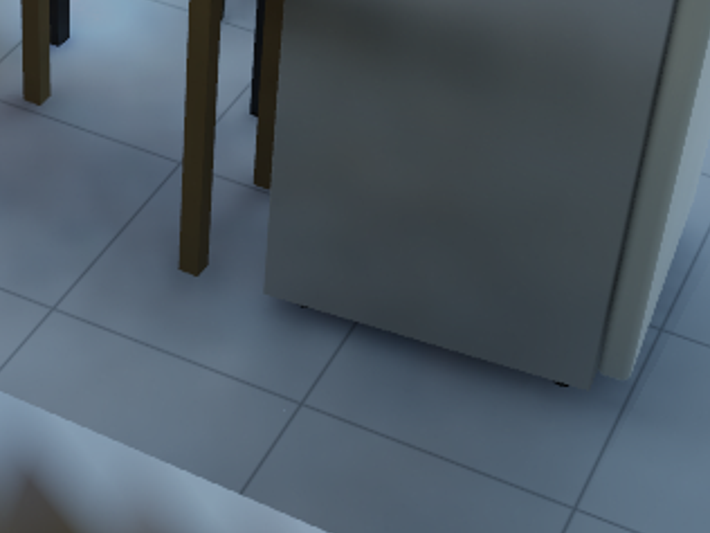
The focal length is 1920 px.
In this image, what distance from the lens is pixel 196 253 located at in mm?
3191

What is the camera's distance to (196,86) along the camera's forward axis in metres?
2.977

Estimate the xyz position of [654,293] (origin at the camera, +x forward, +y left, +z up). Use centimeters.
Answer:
(303.8, -46.7, -4.1)

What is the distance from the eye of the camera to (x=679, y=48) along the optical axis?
263.5 centimetres

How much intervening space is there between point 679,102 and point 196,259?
2.972 feet

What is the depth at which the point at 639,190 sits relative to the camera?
2.799 meters

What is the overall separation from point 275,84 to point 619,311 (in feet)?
2.406

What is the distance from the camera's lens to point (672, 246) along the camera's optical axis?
3159mm

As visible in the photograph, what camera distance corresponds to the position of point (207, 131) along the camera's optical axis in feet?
9.961

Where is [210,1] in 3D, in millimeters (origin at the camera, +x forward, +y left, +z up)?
(2866, 217, 398)

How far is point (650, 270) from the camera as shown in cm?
287.7

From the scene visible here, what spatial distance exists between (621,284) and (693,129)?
0.258 metres

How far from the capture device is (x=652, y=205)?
2.803 m

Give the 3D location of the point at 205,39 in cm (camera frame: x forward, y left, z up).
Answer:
(291.3, 22.8, 34.6)

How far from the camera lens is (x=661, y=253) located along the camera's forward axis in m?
2.918
